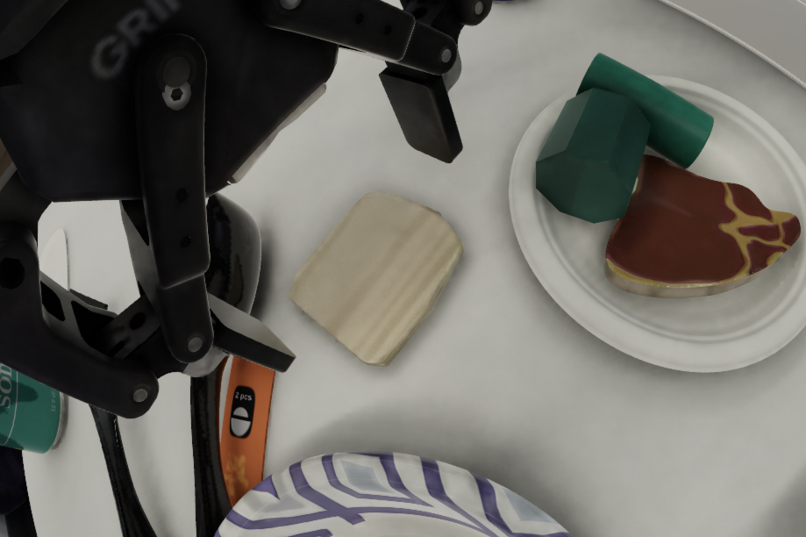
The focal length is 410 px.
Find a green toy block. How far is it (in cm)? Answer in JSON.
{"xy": [583, 177], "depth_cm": 14.4}
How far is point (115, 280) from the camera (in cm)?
21.9
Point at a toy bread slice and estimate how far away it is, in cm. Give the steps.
Pixel: (388, 239)
Edge pixels: (330, 334), (432, 209)
Size in pixels = √((432 - 330)² + (334 - 209)²) = 161 px
Physical size ≈ 7.0 cm
Depth = focal length · physical size / size in pixels = 410 · 7.0 / 161 = 17.8 cm
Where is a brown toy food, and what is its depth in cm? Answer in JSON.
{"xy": [717, 219], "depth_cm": 14.5}
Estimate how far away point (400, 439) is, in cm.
15.1
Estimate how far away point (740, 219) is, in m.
0.142
